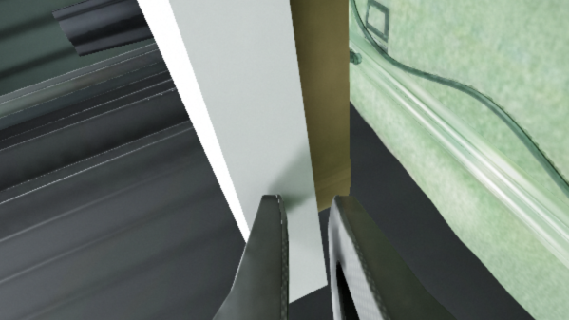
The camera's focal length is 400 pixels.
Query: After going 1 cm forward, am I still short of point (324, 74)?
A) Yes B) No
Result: A) Yes
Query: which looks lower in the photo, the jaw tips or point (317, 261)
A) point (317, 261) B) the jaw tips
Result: A) point (317, 261)
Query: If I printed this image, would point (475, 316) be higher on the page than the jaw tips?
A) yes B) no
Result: B) no
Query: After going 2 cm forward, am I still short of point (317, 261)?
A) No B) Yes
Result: A) No
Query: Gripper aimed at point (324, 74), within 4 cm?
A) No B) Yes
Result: B) Yes
